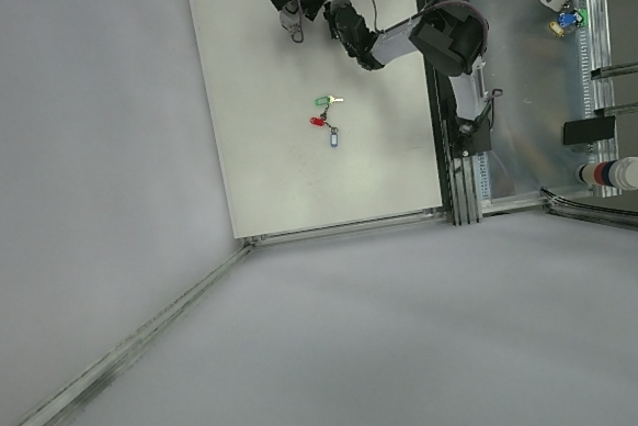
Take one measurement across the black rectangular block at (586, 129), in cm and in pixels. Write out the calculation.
Physical size ~ 16.3 cm
Endpoints: (563, 133), (614, 126)
Apparent size = sqrt((614 - 563)**2 + (133 - 126)**2) = 51 px
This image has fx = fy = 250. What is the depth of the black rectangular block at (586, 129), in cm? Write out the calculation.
Distance from the camera = focal length * physical size / apparent size = 250 * 16.3 / 51 = 79.9 cm
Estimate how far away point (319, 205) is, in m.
0.855
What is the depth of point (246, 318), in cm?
47.4
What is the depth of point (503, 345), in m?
0.313
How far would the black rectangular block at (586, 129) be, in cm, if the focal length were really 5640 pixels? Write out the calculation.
Distance from the camera = focal length * physical size / apparent size = 5640 * 16.3 / 51 = 1802.6 cm
